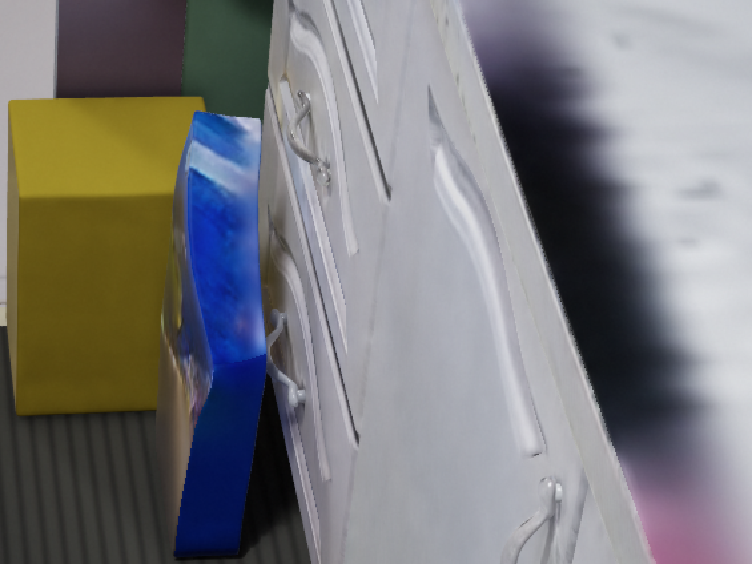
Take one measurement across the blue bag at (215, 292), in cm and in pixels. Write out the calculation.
True size: about 37.4 cm
Edge pixels: (202, 555), (225, 116)
Apparent size = sqrt((225 - 202)^2 + (555 - 116)^2) = 440 px
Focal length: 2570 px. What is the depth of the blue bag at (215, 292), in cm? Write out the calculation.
Distance = focal length * true size / apparent size = 2570 * 37.4 / 440 = 218.4 cm
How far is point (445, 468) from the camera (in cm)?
158.2
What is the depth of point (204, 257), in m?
2.007
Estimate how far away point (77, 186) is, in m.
2.127
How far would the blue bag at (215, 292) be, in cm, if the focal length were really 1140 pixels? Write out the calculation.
Distance = focal length * true size / apparent size = 1140 * 37.4 / 440 = 96.9 cm
